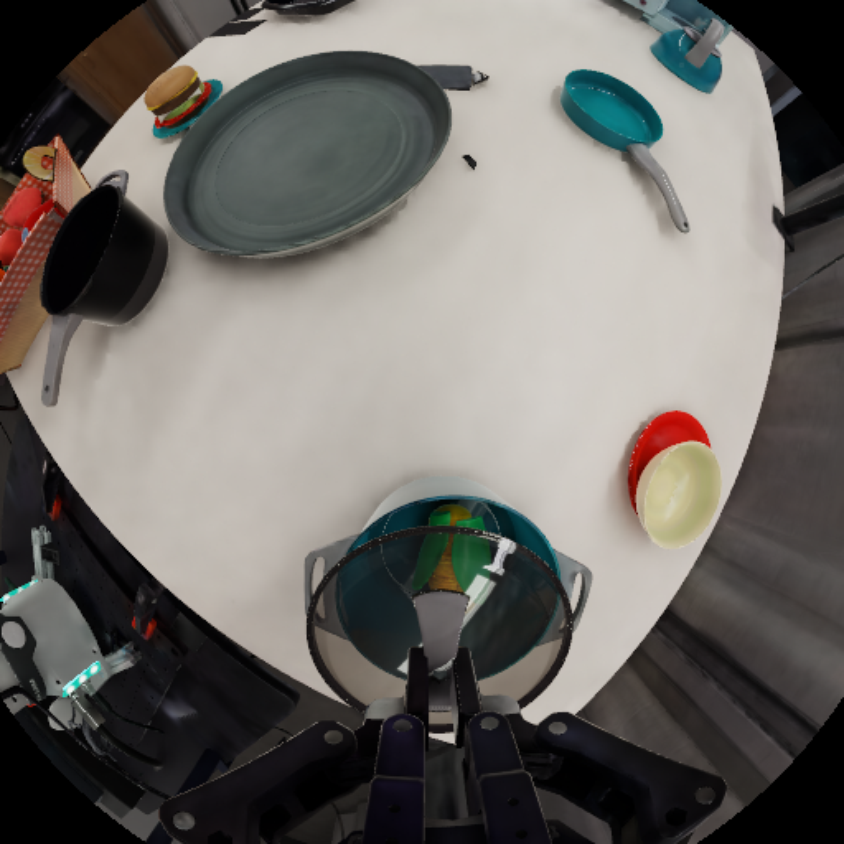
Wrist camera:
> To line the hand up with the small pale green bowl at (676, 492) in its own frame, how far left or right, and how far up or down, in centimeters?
right: 20.0, up: 3.6
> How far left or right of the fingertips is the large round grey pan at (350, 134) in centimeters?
left: 6.8
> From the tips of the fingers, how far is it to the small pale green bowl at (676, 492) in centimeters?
23.2
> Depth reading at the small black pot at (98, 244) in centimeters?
19.9
